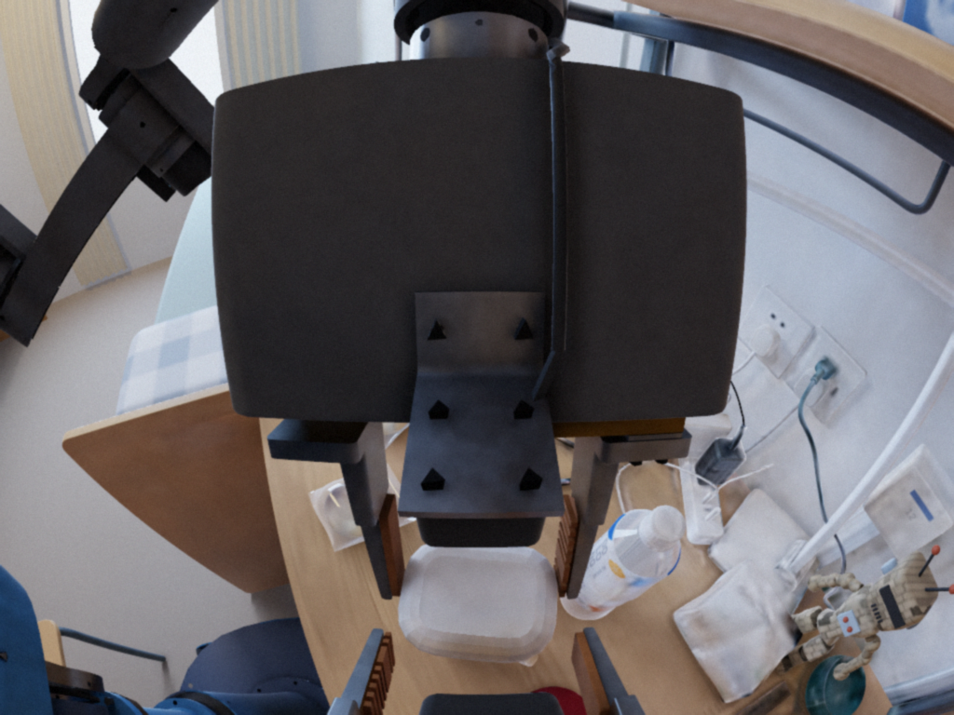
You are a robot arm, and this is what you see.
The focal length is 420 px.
lateral gap from the gripper to the white packet at (726, 621) ... right by 24.6 cm
lateral gap from the gripper to the white rounded block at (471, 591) ... left by 0.4 cm
lateral gap from the gripper to the point at (72, 201) ... left by 33.1 cm
lateral gap from the gripper to the point at (729, 612) ... right by 25.1 cm
lateral gap from the gripper to the point at (767, 622) ... right by 28.2 cm
EE vertical move in image to aim at the white rounded block ... up
